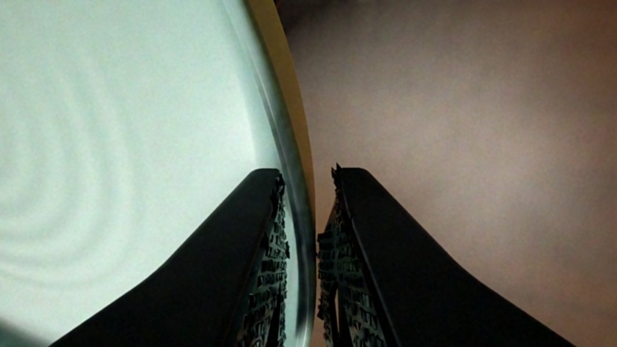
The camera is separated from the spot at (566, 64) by 0.118 metres.
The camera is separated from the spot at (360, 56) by 0.132 metres.
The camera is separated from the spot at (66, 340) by 0.037 metres.
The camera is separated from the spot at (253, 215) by 0.059 metres.
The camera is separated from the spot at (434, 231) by 0.165 metres.
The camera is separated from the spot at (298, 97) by 0.069 metres.
